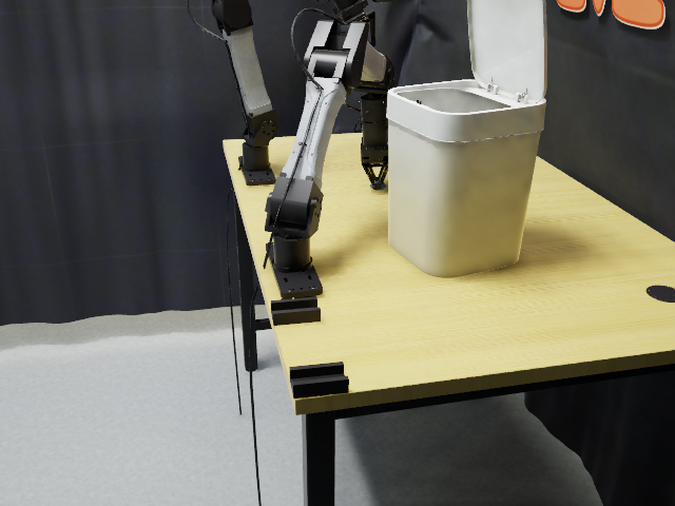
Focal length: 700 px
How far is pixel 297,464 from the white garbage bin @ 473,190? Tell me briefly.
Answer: That's roughly 1.02 metres.
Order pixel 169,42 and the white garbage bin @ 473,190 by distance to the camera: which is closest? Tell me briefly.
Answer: The white garbage bin @ 473,190.
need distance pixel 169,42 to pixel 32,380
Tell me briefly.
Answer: It's about 1.11 metres.
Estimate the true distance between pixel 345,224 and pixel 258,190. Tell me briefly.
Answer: Roughly 0.27 metres.
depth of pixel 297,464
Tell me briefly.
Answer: It's 1.84 metres away.
